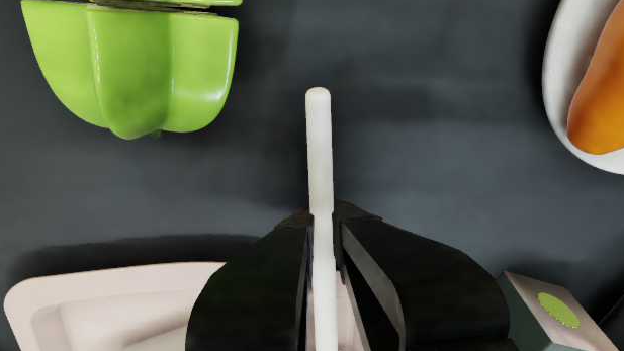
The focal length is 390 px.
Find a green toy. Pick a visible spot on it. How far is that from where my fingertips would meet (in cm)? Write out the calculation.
Where the fingertips would meet: pixel (319, 209), depth ≈ 14.9 cm
Green toy: pixel (128, 46), depth ≈ 8.0 cm
Ahead = object depth - fingertip depth = 8.0 - 14.9 = -6.9 cm
Right of the fingertips ≈ -4.1 cm
Down from the fingertips ≈ -4.2 cm
Total distance = sqrt(ahead^2 + right^2 + down^2) = sqrt((-6.9)^2 + (-4.1)^2 + (-4.2)^2) = 9.1 cm
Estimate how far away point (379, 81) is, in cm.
13.0
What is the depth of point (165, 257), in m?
0.16
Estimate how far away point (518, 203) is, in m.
0.16
